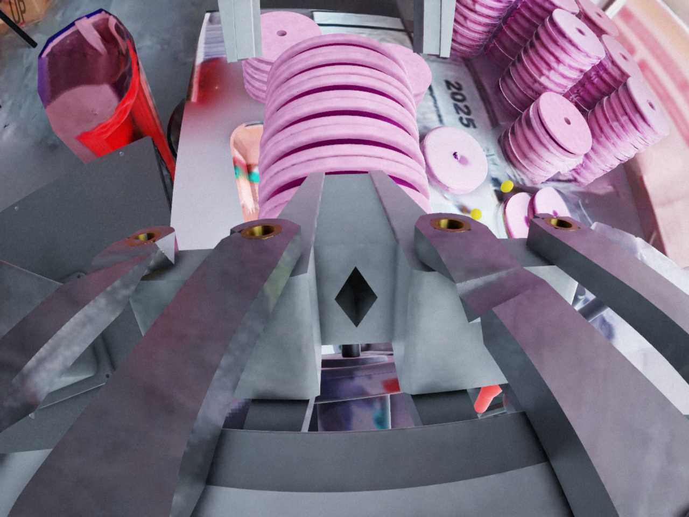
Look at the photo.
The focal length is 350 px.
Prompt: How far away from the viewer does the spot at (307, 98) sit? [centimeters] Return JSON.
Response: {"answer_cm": 14.9}

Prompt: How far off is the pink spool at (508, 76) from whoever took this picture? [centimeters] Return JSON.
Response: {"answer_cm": 42.2}

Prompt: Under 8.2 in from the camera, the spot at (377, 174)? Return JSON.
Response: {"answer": true}

